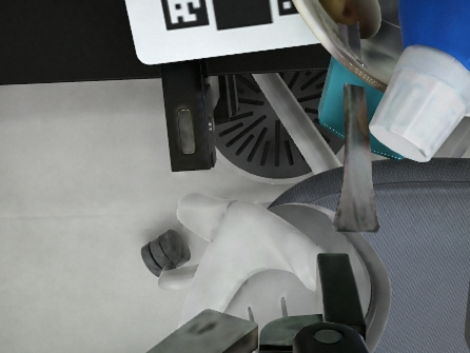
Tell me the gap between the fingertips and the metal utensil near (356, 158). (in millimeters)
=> It's 55 millimeters.
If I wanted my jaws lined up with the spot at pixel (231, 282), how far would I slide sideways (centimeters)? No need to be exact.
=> Approximately 7 centimeters to the left.
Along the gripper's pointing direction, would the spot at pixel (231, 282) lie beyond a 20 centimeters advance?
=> Yes.
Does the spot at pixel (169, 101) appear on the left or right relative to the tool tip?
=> That's left.
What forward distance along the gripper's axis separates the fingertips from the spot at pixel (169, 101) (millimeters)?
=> Estimated 130 millimeters.
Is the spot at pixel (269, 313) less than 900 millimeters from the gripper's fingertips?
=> Yes.
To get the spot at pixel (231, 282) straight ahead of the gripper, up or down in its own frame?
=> For pointing at the spot at pixel (231, 282), the required vertical shift in the tool frame is down.
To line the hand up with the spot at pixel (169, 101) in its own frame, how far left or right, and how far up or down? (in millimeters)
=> Move the gripper 74 millimeters to the left and 19 millimeters up.
